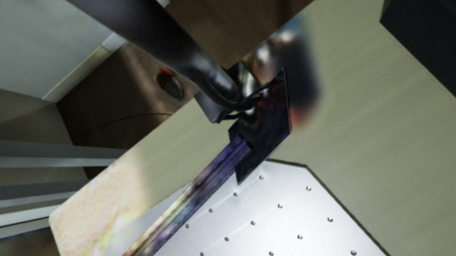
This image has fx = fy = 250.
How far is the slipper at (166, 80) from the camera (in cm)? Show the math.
Physical size ≈ 20.5 cm
Opposite edges: (158, 70), (181, 98)
Apparent size = √((181 - 158)² + (98 - 70)²) = 36 px
Distance = focal length × physical size / apparent size = 250 × 20.5 / 36 = 142.4 cm
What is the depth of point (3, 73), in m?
1.288
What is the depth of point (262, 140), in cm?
30.1
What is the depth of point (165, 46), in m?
0.176
